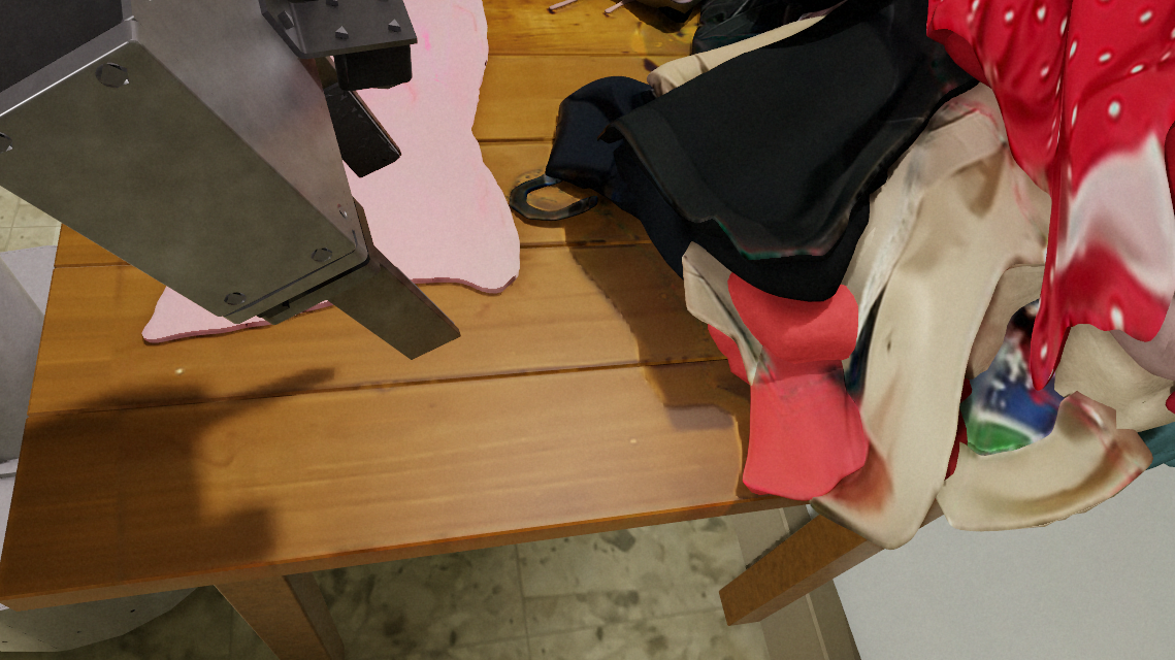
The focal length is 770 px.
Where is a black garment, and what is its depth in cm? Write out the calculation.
Position in the image: (772, 193)
Opposite edges: (688, 227), (968, 73)
Apparent size = sqrt((968 - 688)^2 + (227 - 73)^2) = 320 px
Real size: about 16.7 cm
Distance from the camera = focal length * real size / apparent size = 770 * 16.7 / 320 = 40.2 cm
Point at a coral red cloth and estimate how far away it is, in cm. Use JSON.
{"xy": [811, 388], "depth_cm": 45.0}
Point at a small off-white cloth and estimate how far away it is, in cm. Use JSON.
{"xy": [703, 286], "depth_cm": 45.5}
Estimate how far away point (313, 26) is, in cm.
23.3
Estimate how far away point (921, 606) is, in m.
0.922
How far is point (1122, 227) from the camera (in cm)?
31.5
